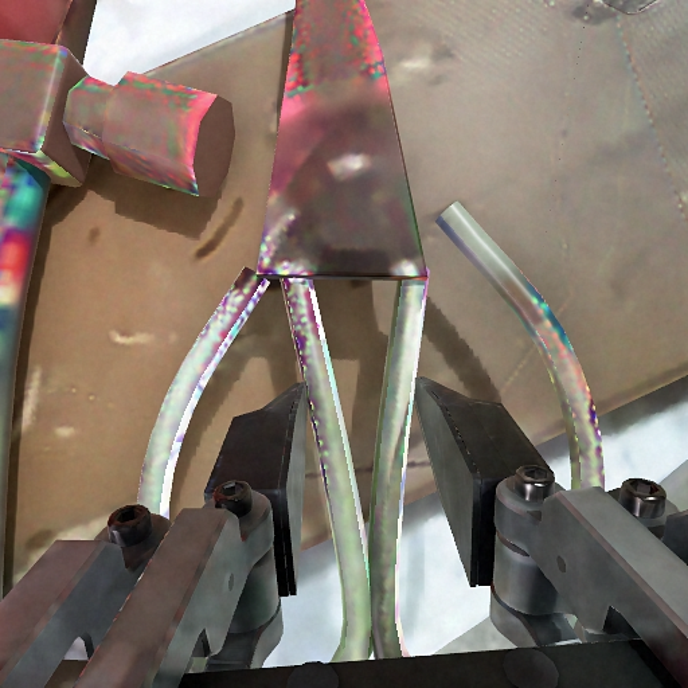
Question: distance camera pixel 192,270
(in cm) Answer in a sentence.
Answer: The depth is 17.4cm.

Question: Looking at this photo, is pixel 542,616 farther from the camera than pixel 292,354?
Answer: no

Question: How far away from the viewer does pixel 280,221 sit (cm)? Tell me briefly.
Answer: Maybe 13.4cm.

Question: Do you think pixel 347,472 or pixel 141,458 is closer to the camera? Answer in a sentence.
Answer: Pixel 347,472 is the nearer one.

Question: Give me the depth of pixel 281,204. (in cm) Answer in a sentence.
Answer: That's 13.4cm.

